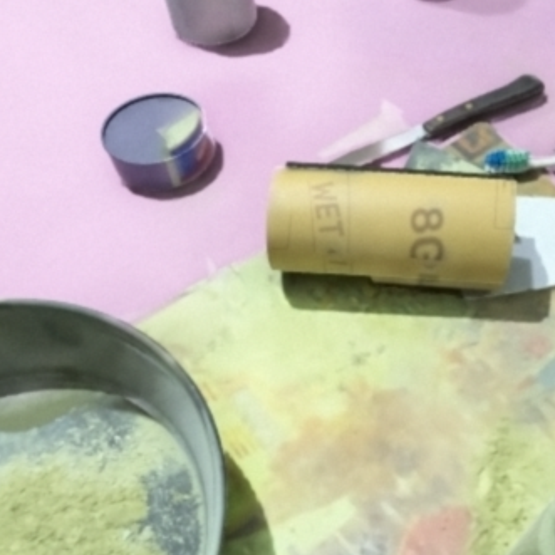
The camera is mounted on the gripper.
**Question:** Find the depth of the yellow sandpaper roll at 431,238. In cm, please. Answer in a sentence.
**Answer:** The yellow sandpaper roll at 431,238 sits 31.9 cm from the camera.

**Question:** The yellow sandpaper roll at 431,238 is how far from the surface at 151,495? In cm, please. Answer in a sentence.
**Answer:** The distance of the surface at 151,495 from the yellow sandpaper roll at 431,238 is about 19.2 cm.

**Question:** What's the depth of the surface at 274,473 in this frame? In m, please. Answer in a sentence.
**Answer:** The distance between the lens and the surface at 274,473 is 0.300 m.

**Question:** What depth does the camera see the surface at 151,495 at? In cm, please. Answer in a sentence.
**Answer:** Seen from the camera, the surface at 151,495 lies at a depth of 29.9 cm.

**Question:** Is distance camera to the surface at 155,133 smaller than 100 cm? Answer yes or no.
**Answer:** Yes.

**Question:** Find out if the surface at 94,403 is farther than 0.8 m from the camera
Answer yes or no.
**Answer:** No.

